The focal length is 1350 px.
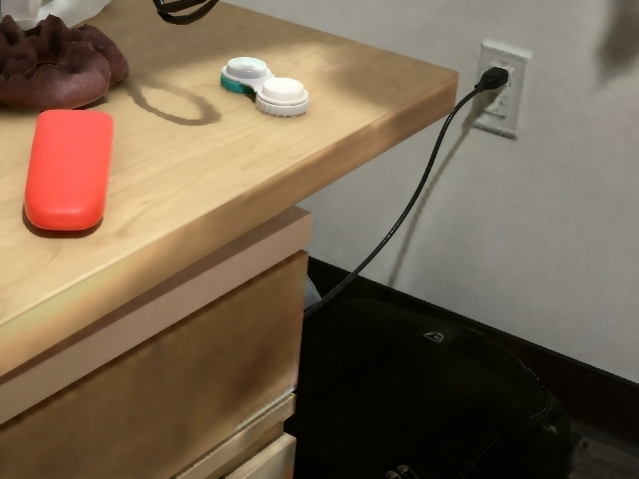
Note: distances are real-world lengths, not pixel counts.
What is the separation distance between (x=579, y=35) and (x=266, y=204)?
3.350ft

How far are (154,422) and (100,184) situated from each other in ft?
0.774

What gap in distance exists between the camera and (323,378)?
58.57 inches

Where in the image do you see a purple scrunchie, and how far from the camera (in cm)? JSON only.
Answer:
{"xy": [44, 85], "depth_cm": 77.0}

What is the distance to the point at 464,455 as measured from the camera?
4.731 feet

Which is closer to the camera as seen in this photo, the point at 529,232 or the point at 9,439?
the point at 9,439

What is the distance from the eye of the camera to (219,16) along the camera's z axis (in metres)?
0.952

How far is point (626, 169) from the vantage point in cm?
169.4

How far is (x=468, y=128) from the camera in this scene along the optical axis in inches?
70.93

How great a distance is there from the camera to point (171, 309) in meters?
0.826

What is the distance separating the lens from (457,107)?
1682 mm

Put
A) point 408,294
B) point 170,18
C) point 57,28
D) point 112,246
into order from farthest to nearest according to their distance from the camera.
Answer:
point 408,294
point 57,28
point 170,18
point 112,246

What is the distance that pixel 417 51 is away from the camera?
70.99 inches

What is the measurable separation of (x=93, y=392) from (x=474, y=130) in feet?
3.580

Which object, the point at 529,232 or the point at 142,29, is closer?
the point at 142,29

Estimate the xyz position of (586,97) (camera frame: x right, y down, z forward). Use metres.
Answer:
(0.333, -0.177, 1.690)

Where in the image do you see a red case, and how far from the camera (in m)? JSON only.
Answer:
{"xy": [81, 184], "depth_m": 0.657}

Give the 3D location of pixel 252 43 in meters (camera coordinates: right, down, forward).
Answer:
(-0.045, -0.132, 0.909)

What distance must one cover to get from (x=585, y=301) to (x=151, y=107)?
3.633 ft
